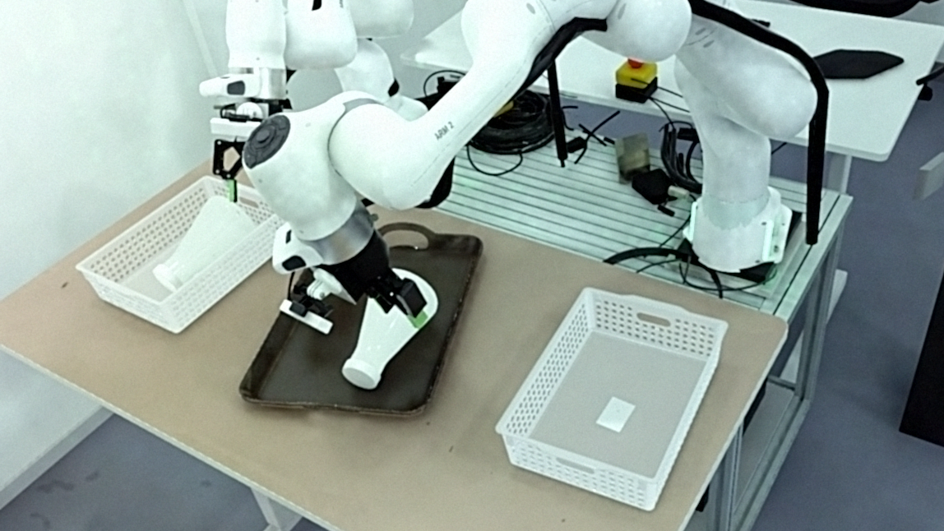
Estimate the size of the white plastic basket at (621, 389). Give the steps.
Real size ≈ 21.5 cm
Opposite edges: (539, 357), (690, 423)
Apparent size = √((690 − 539)² + (423 − 357)²) = 165 px
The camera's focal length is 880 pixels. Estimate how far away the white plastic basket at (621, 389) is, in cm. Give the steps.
Depth = focal length × real size ÷ apparent size = 880 × 21.5 ÷ 165 = 114.7 cm
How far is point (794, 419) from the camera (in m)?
2.12
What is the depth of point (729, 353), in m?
1.26
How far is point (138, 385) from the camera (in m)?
1.32
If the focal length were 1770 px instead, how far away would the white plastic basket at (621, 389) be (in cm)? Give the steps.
Depth = focal length × real size ÷ apparent size = 1770 × 21.5 ÷ 165 = 230.6 cm
